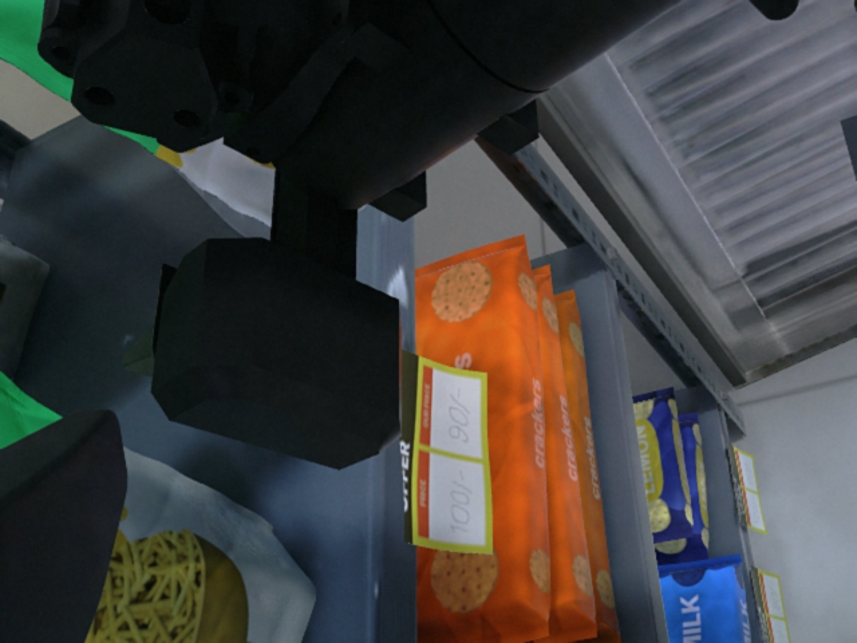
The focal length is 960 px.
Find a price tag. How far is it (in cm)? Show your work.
Pixel: (461, 449)
Opposite edges: (441, 364), (448, 550)
Apparent size = sqrt((448 - 441)^2 + (550 - 364)^2) = 186 px
True size ≈ 9.9 cm
Distance = focal length * true size / apparent size = 960 * 9.9 / 186 = 51.1 cm
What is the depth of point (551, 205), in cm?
87.2
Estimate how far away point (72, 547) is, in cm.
9.4
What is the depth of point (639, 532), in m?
0.774
